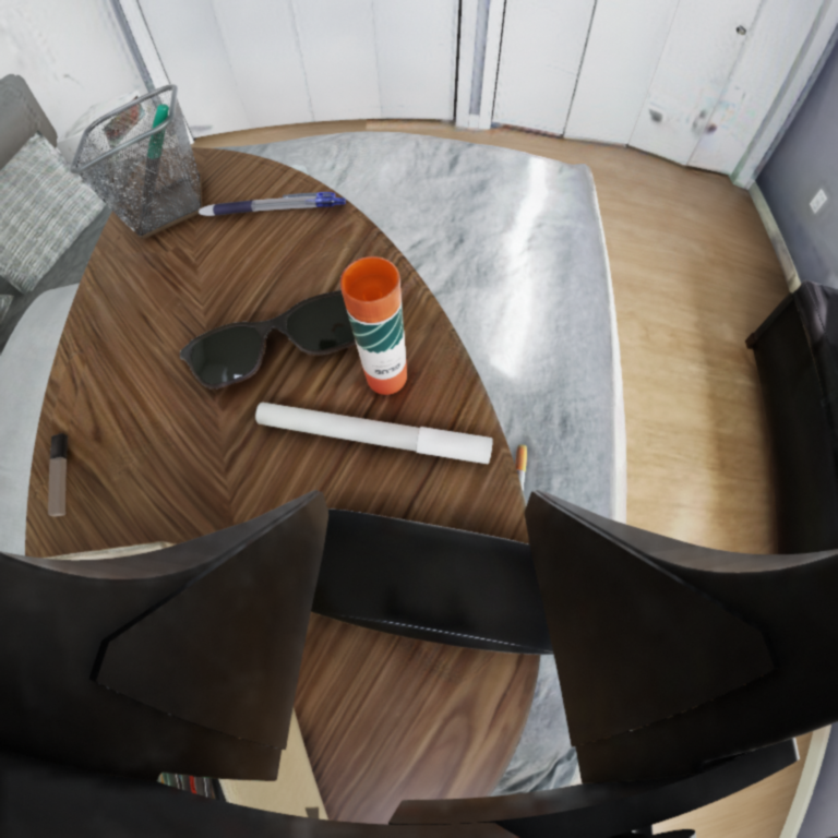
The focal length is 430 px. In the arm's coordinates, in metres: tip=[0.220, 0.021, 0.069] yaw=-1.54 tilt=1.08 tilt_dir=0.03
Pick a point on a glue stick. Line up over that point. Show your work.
Glue stick: at (369, 316)
Where the gripper would land: (424, 530)
Gap right in the picture ≈ -0.024 m
Gap up in the picture ≈ 0.087 m
Picture right, in the arm's axes = (cos(yaw), sin(yaw)) = (cos(-1.54), sin(-1.54)) = (0.031, -1.000)
Picture up, in the arm's axes = (-sin(yaw), cos(yaw)) = (1.000, 0.031)
Move = gap right × picture right + gap up × picture up = -0.024 × (0.031, -1.000) + 0.087 × (1.000, 0.031) = (0.086, 0.027) m
Target = tip + move = (0.220, 0.021) + (0.086, 0.027) = (0.306, 0.048) m
Distance to move = √(0.086² + 0.027²) = 0.090 m
Lined up already (within 0.02 m)? 0.090 ≥ 0.02, so no
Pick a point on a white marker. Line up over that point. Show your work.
White marker: at (403, 437)
Where the gripper would land: (424, 530)
Gap right in the picture ≈ -0.012 m
Gap up in the picture ≈ 0.054 m
Picture right, in the arm's axes = (cos(yaw), sin(yaw)) = (cos(-1.54), sin(-1.54)) = (0.031, -1.000)
Picture up, in the arm's axes = (-sin(yaw), cos(yaw)) = (1.000, 0.031)
Move = gap right × picture right + gap up × picture up = -0.012 × (0.031, -1.000) + 0.054 × (1.000, 0.031) = (0.054, 0.014) m
Target = tip + move = (0.220, 0.021) + (0.054, 0.014) = (0.274, 0.035) m
Distance to move = √(0.054² + 0.014²) = 0.056 m
Lined up already (within 0.02 m)? 0.056 ≥ 0.02, so no
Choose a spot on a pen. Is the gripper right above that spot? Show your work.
Pen: at (220, 208)
Where the gripper would land: (424, 530)
Gap right in the picture ≈ -0.180 m
Gap up in the picture ≈ 0.266 m
Picture right, in the arm's axes = (cos(yaw), sin(yaw)) = (cos(-1.54), sin(-1.54)) = (0.031, -1.000)
Picture up, in the arm's axes = (-sin(yaw), cos(yaw)) = (1.000, 0.031)
Move = gap right × picture right + gap up × picture up = -0.180 × (0.031, -1.000) + 0.266 × (1.000, 0.031) = (0.260, 0.188) m
Target = tip + move = (0.220, 0.021) + (0.260, 0.188) = (0.480, 0.209) m
Distance to move = √(0.260² + 0.188²) = 0.321 m
Lined up (within 0.02 m)? 0.321 ≥ 0.02, so no
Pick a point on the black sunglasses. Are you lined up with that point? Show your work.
Black sunglasses: at (215, 348)
Where the gripper would land: (424, 530)
Gap right in the picture ≈ -0.138 m
Gap up in the picture ≈ 0.112 m
Picture right, in the arm's axes = (cos(yaw), sin(yaw)) = (cos(-1.54), sin(-1.54)) = (0.031, -1.000)
Picture up, in the arm's axes = (-sin(yaw), cos(yaw)) = (1.000, 0.031)
Move = gap right × picture right + gap up × picture up = -0.138 × (0.031, -1.000) + 0.112 × (1.000, 0.031) = (0.108, 0.141) m
Target = tip + move = (0.220, 0.021) + (0.108, 0.141) = (0.328, 0.162) m
Distance to move = √(0.108² + 0.141²) = 0.178 m
Lined up (within 0.02 m)? 0.178 ≥ 0.02, so no
